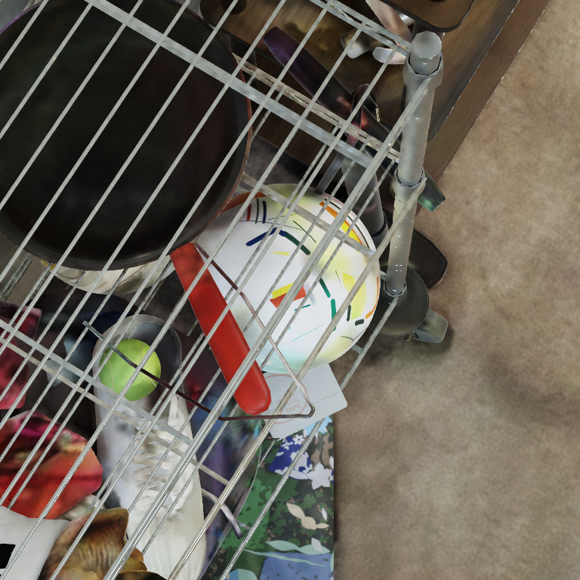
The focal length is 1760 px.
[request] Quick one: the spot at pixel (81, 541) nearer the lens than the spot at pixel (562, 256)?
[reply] Yep
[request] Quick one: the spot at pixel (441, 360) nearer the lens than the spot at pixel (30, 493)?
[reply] Nope
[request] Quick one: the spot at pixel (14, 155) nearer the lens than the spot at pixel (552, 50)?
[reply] Yep
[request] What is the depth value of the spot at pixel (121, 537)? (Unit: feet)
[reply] The depth is 4.8 ft.
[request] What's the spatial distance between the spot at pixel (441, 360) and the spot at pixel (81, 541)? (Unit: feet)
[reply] I get 2.7 ft.
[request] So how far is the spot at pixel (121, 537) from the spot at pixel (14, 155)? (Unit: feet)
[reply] Approximately 1.2 ft.
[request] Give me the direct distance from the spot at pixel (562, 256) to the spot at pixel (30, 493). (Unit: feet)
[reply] About 2.5 ft, straight-line.
